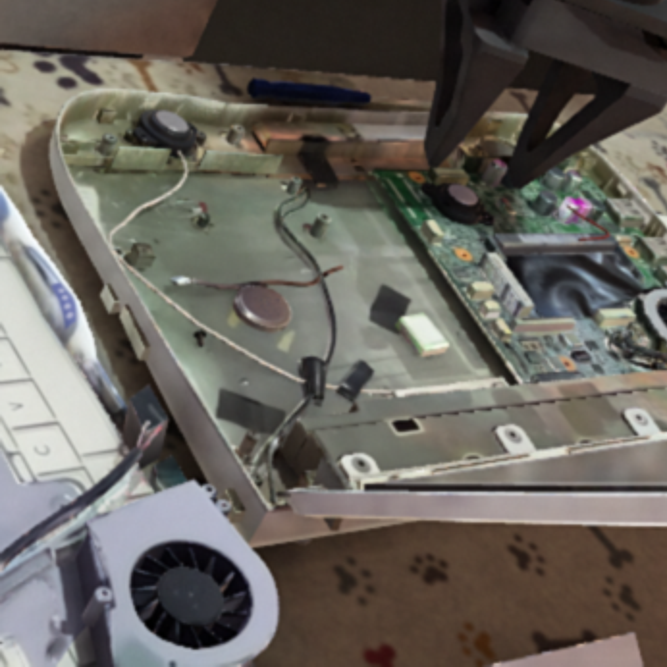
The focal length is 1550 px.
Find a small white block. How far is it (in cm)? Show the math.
Pixel: (423, 332)
Opposite edges: (407, 316), (437, 353)
Size in the image = sqrt((437 - 407)**2 + (353 - 316)**2) = 48 px
Real size ~ 1.7 cm
Depth = focal length * real size / size in the image = 1550 * 1.7 / 48 = 54.9 cm
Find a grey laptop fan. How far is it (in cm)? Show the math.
Pixel: (180, 602)
Opposite edges: (81, 590), (267, 567)
Size in the image = sqrt((267 - 81)**2 + (590 - 567)**2) = 187 px
Real size ~ 4.8 cm
Depth = focal length * real size / size in the image = 1550 * 4.8 / 187 = 39.8 cm
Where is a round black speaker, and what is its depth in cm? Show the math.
Pixel: (444, 197)
Opposite edges: (422, 185), (494, 221)
Size in the image = sqrt((494 - 422)**2 + (221 - 185)**2) = 80 px
Real size ~ 3.2 cm
Depth = focal length * real size / size in the image = 1550 * 3.2 / 80 = 62.0 cm
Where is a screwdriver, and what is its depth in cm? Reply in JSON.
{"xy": [328, 95], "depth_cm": 65.2}
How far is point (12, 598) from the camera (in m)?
0.377
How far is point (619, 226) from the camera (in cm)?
67.1
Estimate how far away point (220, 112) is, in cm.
58.9
